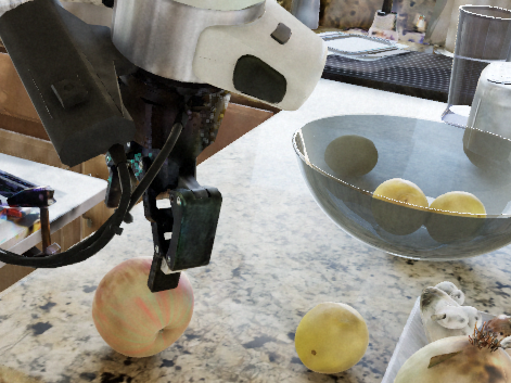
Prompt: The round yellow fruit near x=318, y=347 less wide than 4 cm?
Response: nope

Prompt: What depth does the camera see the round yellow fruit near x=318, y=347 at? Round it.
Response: approx. 62 cm

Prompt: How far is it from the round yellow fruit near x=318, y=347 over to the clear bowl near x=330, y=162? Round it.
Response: approx. 37 cm

